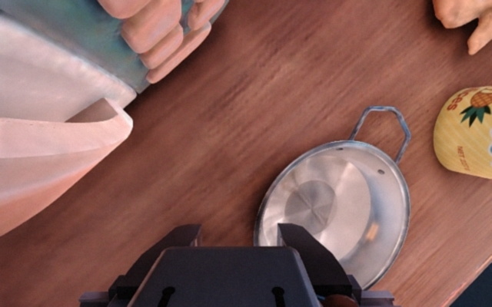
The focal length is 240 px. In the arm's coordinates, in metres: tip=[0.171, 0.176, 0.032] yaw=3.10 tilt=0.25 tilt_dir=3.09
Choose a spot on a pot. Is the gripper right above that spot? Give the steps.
Pot: pixel (350, 195)
Spot straight below the gripper: (228, 216)
Gap right in the picture ~ 0.084 m
Gap up in the picture ~ 0.007 m
Picture right, in the arm's axes = (cos(yaw), sin(yaw)) = (cos(3.10), sin(3.10)) = (-0.999, 0.042)
Picture up, in the arm's axes = (-sin(yaw), cos(yaw)) = (-0.042, -0.999)
Move = gap right * picture right + gap up * picture up = 0.084 * (-0.999, 0.042) + 0.007 * (-0.042, -0.999) = (-0.084, -0.003) m
Target = tip + move = (0.171, 0.176) + (-0.084, -0.003) = (0.087, 0.173) m
Length of the move = sqrt((-0.084)**2 + (-0.003)**2) = 0.084 m
Lined up (within 0.02 m)? 0.084 >= 0.02, so no
